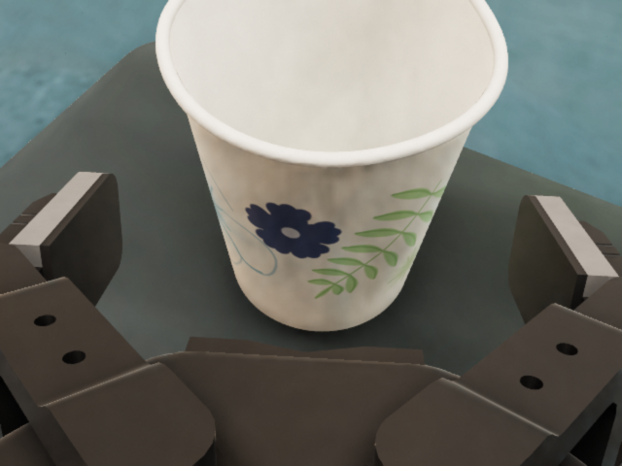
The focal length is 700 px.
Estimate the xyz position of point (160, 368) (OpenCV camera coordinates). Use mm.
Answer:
(-15, 14, 72)

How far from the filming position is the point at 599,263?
116mm

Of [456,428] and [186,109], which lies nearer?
[456,428]

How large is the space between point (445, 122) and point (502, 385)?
0.360ft

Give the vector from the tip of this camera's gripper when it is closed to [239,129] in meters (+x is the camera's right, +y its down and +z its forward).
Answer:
(-0.021, -0.025, 0.038)

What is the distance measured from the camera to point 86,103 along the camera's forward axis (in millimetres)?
248

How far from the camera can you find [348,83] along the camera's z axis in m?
0.194

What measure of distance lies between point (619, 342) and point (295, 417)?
4.0 centimetres

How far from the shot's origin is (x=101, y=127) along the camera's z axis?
241mm

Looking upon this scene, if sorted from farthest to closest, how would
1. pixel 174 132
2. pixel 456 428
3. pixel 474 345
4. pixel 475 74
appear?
pixel 174 132 → pixel 474 345 → pixel 475 74 → pixel 456 428

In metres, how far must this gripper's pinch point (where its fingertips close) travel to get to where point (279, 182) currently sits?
0.022

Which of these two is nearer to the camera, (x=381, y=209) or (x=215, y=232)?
(x=381, y=209)

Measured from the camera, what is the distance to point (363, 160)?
0.125m

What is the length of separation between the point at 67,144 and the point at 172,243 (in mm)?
57

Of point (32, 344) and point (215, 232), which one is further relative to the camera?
point (215, 232)

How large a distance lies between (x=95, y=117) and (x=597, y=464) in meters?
0.203

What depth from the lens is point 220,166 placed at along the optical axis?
0.476 feet

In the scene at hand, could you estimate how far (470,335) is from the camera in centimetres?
19.5

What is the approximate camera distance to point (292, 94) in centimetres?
19.7

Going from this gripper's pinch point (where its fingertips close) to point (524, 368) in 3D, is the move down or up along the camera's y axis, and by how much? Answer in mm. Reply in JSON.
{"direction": "down", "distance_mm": 19}

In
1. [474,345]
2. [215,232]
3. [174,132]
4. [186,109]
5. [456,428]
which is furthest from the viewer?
[174,132]

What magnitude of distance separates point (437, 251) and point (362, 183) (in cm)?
8.3

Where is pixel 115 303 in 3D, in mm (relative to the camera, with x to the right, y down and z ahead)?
(-56, 20, 199)

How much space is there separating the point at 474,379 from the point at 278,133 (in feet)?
0.459

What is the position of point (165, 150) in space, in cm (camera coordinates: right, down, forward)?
(-4.9, -2.8, 23.5)

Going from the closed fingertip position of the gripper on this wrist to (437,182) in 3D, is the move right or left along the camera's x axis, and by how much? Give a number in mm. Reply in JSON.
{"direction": "right", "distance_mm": 26}

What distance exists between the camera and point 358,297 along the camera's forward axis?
0.591ft
